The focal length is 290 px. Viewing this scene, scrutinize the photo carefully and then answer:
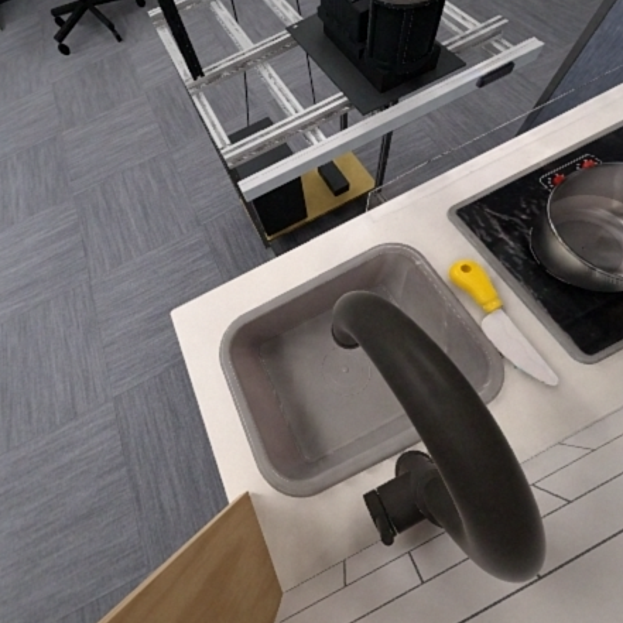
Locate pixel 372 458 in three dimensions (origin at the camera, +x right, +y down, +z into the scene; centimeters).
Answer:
(5.0, 12.4, 25.8)

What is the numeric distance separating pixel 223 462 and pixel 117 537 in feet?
2.934

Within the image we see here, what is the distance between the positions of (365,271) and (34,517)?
1253 millimetres

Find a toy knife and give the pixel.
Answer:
[512,345]

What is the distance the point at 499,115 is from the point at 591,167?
122.0cm

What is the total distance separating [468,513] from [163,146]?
1.669 m

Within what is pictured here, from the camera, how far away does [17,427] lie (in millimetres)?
953

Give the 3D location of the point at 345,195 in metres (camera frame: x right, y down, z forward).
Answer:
(0.116, -0.418, 1.004)

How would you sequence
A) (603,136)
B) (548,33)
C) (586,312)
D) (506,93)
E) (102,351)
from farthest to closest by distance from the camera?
1. (548,33)
2. (506,93)
3. (102,351)
4. (603,136)
5. (586,312)

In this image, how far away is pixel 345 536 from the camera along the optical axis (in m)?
0.249

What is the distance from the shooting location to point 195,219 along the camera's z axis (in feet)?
3.752

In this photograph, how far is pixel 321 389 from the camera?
1.134 feet

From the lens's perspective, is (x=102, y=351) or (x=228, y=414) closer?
(x=228, y=414)

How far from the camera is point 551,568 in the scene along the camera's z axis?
0.147 metres

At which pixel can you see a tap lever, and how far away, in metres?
[377, 516], 0.206 metres

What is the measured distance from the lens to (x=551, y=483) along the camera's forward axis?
0.682 ft

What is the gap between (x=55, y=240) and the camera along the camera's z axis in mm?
1182

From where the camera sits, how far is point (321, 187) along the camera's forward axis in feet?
3.364

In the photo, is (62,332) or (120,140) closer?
(62,332)
